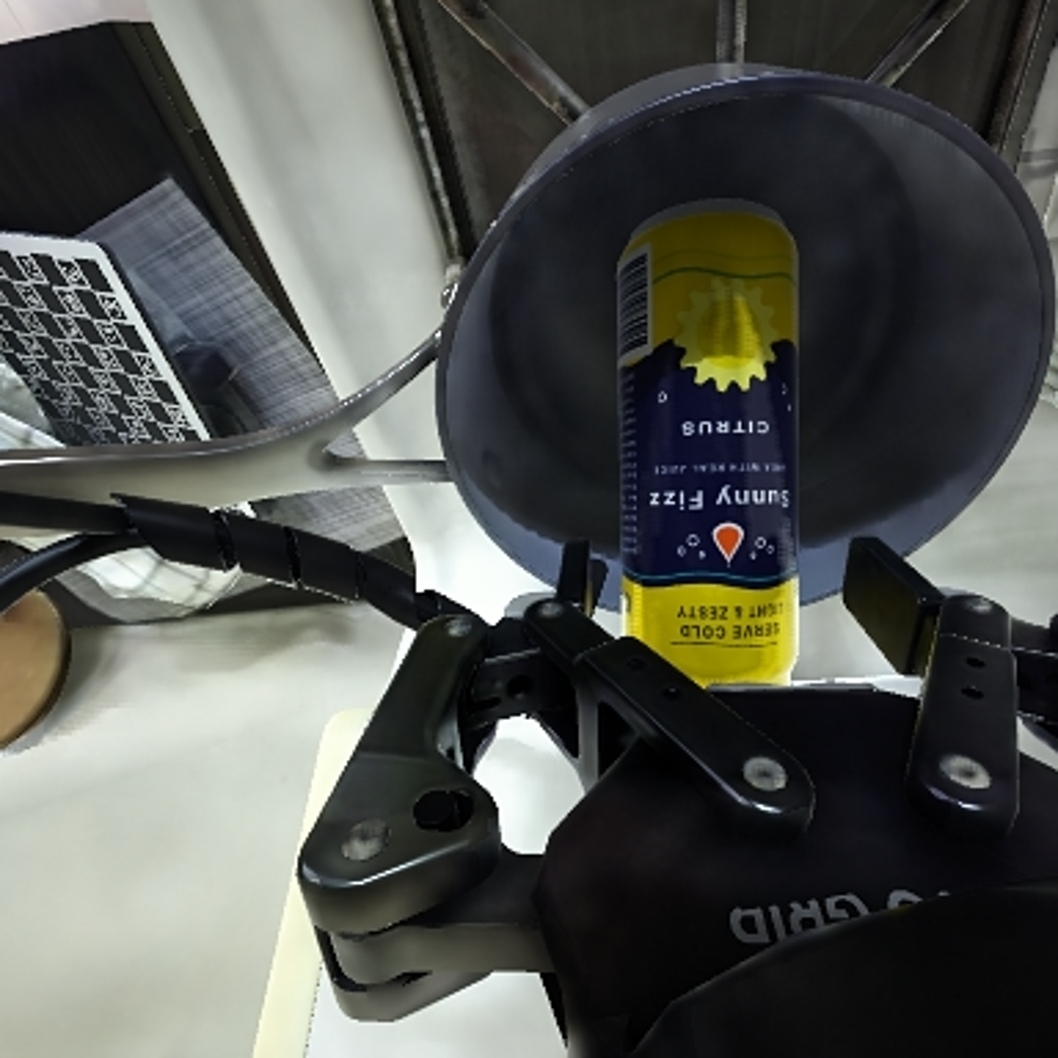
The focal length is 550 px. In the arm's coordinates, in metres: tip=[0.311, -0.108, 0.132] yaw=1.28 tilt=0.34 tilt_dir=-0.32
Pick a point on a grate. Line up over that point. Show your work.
Grate: at (398, 64)
Where the gripper would land: (689, 451)
Offset right in the image ≈ -0.105 m
Offset up in the image ≈ 0.113 m
Image right, in the arm's axes = (cos(yaw), sin(yaw)) = (cos(1.28), sin(1.28)) = (0.287, 0.958)
Image up, in the arm's axes = (-sin(yaw), cos(yaw)) = (-0.958, 0.287)
Move = offset right · image right + offset up · image up = -0.105 · (0.287, 0.958) + 0.113 · (-0.958, 0.287) = (-0.138, -0.068) m
New position = tip + move = (0.311, -0.108) + (-0.138, -0.068) = (0.173, -0.176) m
Length of the move = √((-0.138)² + (-0.068)²) = 0.154 m
Lined up already (within 0.02 m)? 0.154 ≥ 0.02, so no
